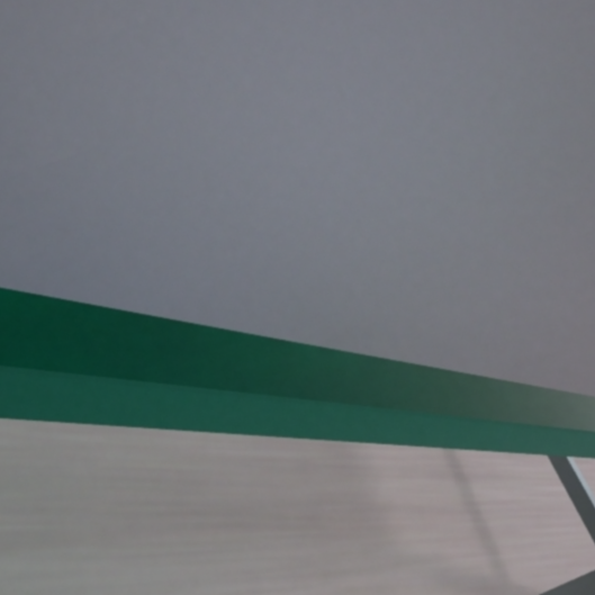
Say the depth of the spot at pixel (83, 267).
It's 183mm away.
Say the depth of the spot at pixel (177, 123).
It's 157mm away.
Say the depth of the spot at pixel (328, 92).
It's 163mm away.
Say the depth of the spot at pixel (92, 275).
It's 186mm away.
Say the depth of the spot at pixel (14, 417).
It's 187mm away.
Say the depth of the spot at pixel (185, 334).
It's 209mm away.
